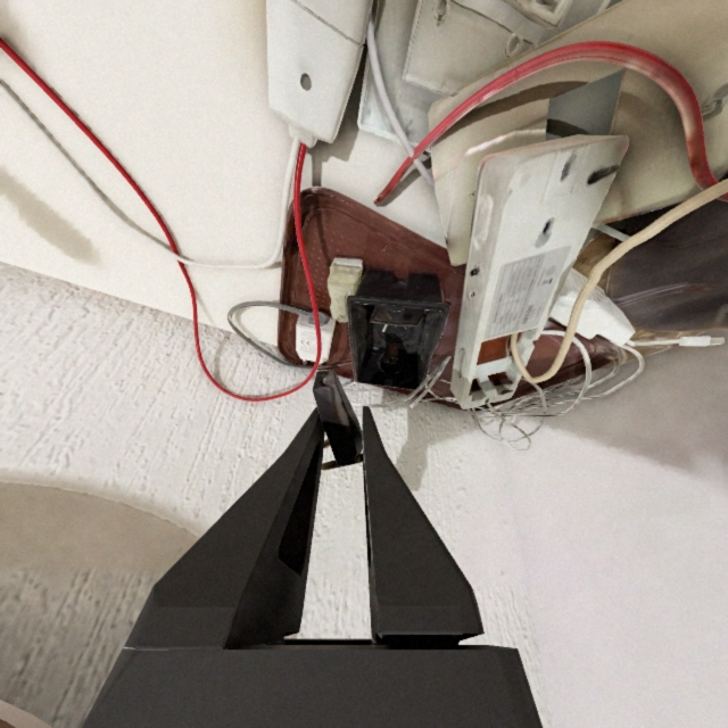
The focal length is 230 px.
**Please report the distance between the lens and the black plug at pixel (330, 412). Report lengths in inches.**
Approximately 4.0 inches

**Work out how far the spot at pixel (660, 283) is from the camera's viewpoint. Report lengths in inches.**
Approximately 5.6 inches

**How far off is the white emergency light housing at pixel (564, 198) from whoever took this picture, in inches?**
Approximately 3.8 inches

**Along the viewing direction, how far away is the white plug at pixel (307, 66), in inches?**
Approximately 3.5 inches

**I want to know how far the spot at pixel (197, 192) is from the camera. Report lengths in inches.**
Approximately 5.8 inches

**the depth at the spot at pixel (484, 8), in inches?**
Approximately 3.1 inches

